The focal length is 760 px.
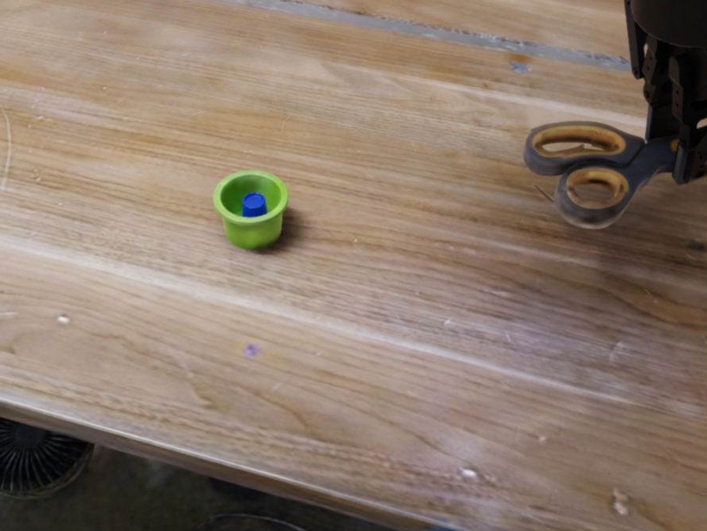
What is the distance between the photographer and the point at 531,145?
1.694 feet

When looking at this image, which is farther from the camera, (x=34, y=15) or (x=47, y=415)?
(x=34, y=15)

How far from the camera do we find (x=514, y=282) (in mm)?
532

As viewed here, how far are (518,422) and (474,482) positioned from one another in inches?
1.97

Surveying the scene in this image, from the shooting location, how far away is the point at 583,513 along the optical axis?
1.394ft

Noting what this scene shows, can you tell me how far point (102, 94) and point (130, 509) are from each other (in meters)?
0.881

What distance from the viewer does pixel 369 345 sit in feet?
1.612

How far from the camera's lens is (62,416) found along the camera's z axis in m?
0.447

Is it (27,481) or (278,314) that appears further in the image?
(27,481)

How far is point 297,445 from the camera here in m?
0.443

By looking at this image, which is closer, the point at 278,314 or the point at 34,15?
the point at 278,314

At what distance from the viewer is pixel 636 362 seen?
1.619 feet

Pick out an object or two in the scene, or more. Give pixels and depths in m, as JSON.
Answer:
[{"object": "green cup", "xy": [228, 199], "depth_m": 0.542}]

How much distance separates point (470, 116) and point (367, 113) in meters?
0.087

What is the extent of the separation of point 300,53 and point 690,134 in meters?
0.359

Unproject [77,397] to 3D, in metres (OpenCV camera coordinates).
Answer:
(-0.167, 0.080, 0.455)

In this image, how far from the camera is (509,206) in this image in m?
0.581

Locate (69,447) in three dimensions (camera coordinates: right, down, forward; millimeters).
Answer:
(-480, 308, 1275)
